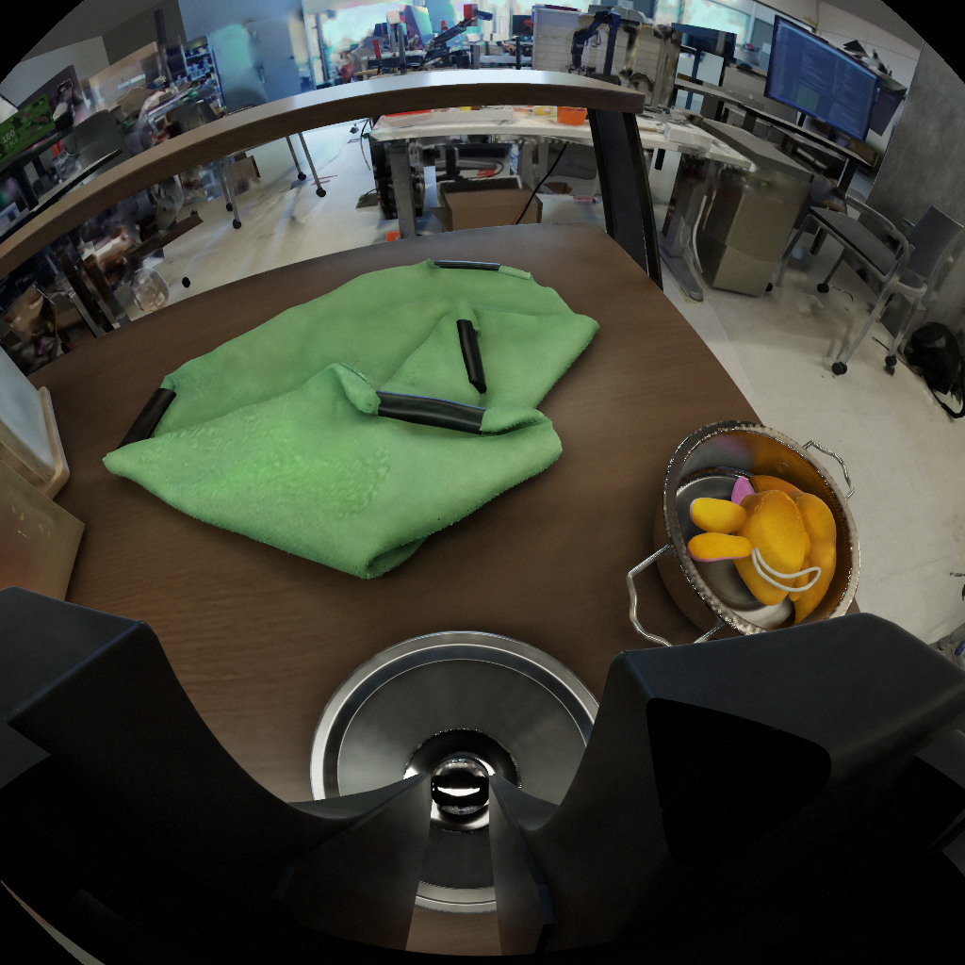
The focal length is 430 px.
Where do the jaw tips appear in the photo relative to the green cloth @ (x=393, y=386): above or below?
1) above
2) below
2) below
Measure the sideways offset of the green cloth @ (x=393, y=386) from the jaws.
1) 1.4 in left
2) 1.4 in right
1) 1.4 in left
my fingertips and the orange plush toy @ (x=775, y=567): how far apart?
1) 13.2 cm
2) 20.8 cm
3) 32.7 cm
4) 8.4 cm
1) 13.2 cm
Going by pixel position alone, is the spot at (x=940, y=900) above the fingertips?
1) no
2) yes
1) no
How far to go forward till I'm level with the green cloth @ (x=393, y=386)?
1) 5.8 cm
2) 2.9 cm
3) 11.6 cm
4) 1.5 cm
3) 11.6 cm
